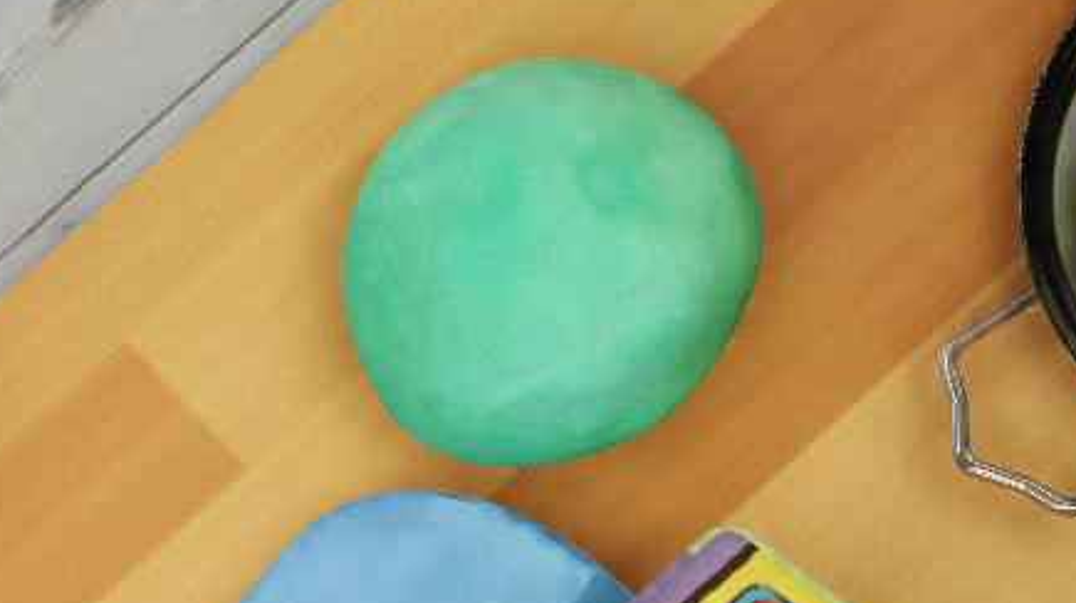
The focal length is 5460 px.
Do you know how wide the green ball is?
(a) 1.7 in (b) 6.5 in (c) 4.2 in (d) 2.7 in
(d) 2.7 in
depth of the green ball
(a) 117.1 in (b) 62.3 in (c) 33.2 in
(c) 33.2 in
